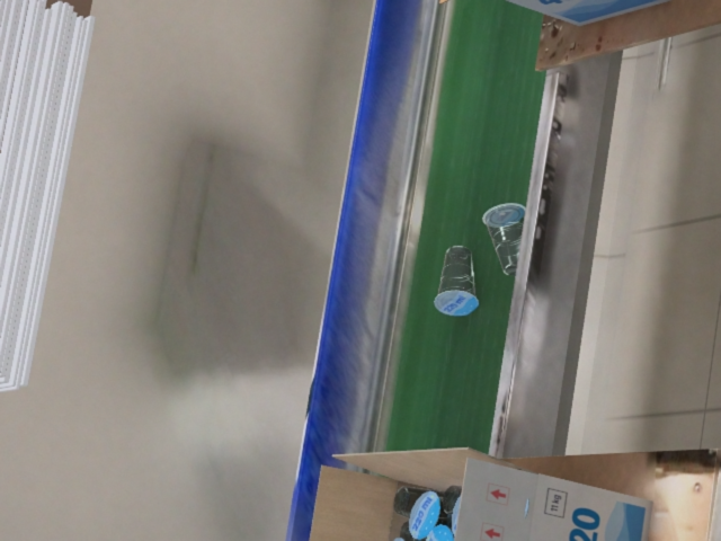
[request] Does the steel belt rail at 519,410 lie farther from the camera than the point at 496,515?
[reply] Yes.
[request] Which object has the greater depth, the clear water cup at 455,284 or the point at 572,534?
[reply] clear water cup at 455,284
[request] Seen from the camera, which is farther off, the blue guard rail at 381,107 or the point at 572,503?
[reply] blue guard rail at 381,107
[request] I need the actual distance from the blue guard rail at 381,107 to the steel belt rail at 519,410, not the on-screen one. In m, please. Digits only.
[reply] 0.64
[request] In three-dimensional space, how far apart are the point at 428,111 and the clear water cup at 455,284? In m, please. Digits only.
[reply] 0.36
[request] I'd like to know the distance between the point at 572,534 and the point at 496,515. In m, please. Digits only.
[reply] 0.11
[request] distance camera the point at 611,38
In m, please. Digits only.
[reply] 3.56
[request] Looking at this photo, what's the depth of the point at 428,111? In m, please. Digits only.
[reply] 4.03
